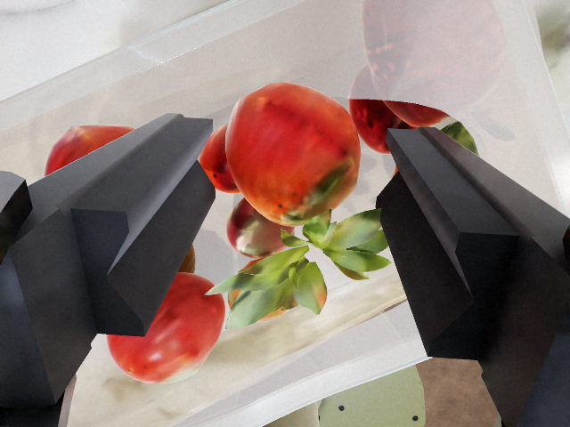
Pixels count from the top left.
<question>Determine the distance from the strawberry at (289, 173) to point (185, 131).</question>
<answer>The 3D distance between the strawberry at (289, 173) and point (185, 131) comes to 26 millimeters.</answer>
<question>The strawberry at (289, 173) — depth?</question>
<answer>From the viewpoint of this photo, the strawberry at (289, 173) is 98 millimeters away.</answer>
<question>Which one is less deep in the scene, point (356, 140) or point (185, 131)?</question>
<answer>In the depth comparison of point (356, 140) and point (185, 131), the closer one is point (185, 131).</answer>
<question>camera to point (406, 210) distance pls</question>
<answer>Point (406, 210) appears at a camera distance of 89 millimeters.</answer>
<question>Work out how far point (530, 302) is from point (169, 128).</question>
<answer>As the crow flies, point (530, 302) to point (169, 128) is 76 millimeters.</answer>
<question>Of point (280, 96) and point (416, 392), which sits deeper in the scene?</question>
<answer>Measured from the camera, the farther of point (280, 96) and point (416, 392) is point (416, 392).</answer>
